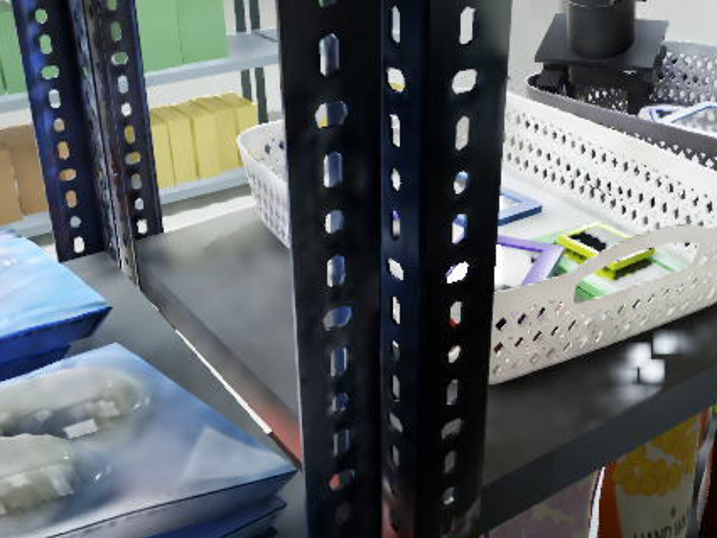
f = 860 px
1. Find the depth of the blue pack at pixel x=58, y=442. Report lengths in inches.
Estimated at 12.6 inches.
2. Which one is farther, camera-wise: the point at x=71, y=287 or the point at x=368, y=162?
That would be the point at x=71, y=287.
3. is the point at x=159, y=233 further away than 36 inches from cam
No
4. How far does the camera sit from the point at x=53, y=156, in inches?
24.4 inches.
